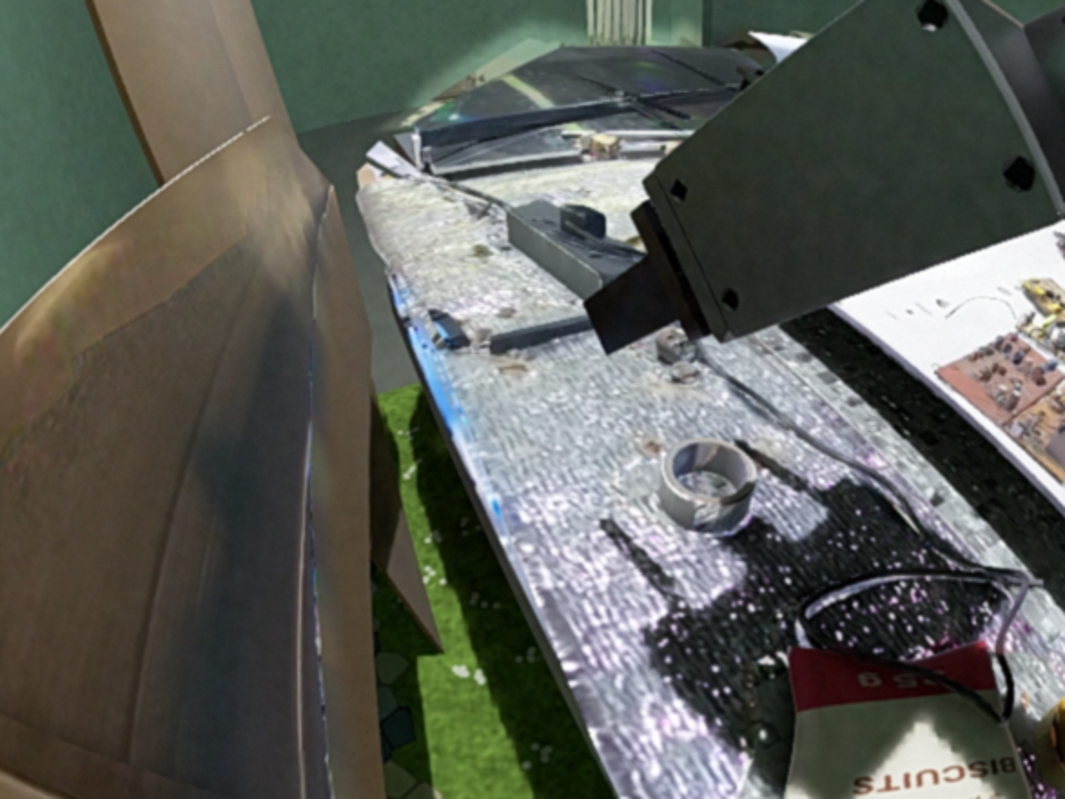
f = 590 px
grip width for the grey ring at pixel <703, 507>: 0.045 m
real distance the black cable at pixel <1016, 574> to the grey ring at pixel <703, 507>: 0.169 m
